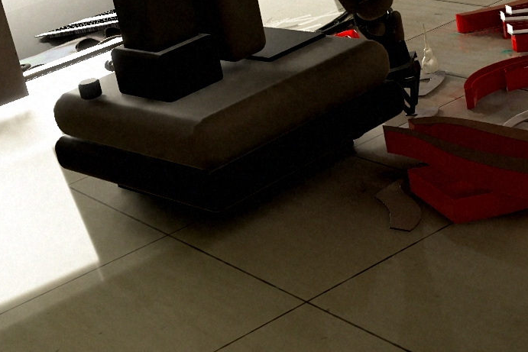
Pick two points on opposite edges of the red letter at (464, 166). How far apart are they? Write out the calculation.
Actual size ~ 5.4 cm
Edges: (461, 180), (469, 148)
Size in pixels = sqrt((469 - 461)**2 + (180 - 148)**2) = 33 px
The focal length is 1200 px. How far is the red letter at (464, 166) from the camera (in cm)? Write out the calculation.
Distance = focal length * actual size / size in pixels = 1200 * 5.4 / 33 = 196.4 cm
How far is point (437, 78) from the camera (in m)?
2.530
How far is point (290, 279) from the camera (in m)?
1.819
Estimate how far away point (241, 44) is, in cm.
215.0
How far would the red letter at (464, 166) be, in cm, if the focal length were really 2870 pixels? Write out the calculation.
Distance = focal length * actual size / size in pixels = 2870 * 5.4 / 33 = 469.6 cm
